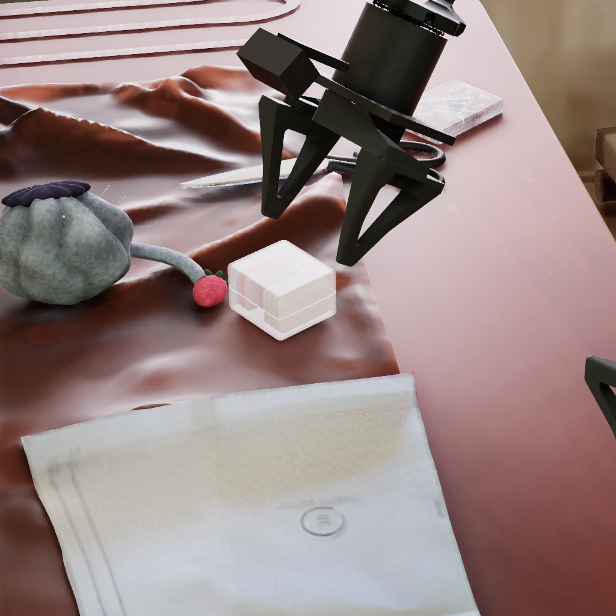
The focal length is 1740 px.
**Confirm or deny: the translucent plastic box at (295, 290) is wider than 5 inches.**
no

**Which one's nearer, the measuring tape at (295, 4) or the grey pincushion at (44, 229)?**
It's the grey pincushion.

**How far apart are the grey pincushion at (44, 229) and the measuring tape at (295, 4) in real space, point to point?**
Around 20.4 inches.

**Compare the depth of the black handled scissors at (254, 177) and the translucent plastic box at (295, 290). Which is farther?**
That's the black handled scissors.

